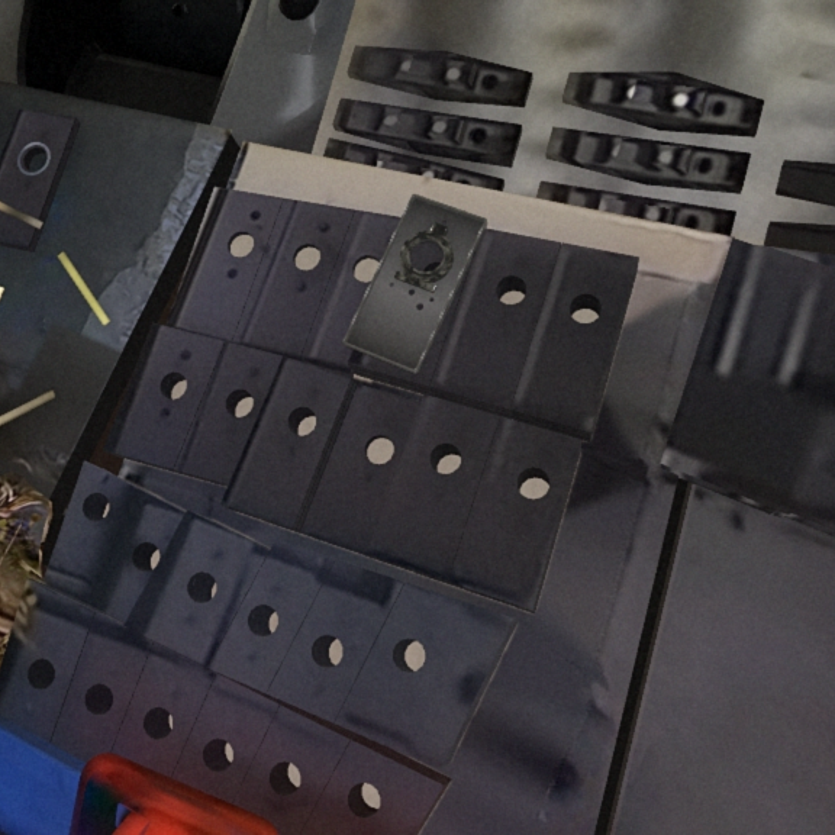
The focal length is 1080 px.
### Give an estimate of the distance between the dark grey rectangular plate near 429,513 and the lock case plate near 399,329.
4.7 inches

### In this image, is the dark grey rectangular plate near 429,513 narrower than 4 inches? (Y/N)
Y

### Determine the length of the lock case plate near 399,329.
4.3 inches

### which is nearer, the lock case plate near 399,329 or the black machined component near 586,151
the lock case plate

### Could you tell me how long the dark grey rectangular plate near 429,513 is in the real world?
4.1 inches

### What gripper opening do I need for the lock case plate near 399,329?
2.1 inches

